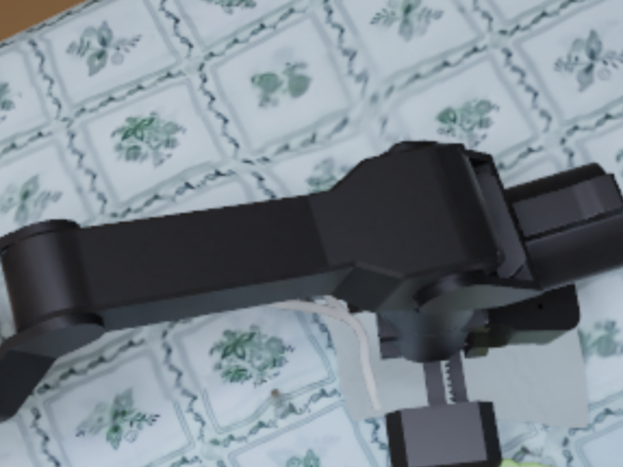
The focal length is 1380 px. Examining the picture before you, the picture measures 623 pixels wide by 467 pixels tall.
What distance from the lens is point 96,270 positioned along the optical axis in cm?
58.4

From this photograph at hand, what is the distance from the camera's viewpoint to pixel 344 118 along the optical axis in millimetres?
970

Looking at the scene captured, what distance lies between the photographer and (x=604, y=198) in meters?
0.696

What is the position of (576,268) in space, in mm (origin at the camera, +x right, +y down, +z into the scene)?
(133, 17, 713)

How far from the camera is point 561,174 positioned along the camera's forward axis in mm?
724

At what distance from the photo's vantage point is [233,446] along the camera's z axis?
909mm

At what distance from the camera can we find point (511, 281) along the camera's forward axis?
2.183ft

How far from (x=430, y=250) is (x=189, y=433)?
335 millimetres

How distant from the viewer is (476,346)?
78.2cm

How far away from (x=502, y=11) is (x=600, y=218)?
12.57 inches

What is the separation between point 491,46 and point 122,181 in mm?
277

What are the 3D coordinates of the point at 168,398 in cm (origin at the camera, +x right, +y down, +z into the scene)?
(-9.5, 10.9, 92.0)

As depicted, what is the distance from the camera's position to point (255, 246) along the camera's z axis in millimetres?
613

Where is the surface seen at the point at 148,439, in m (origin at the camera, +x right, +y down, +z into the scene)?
(-0.108, 0.136, 0.913)

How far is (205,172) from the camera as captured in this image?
38.07 inches
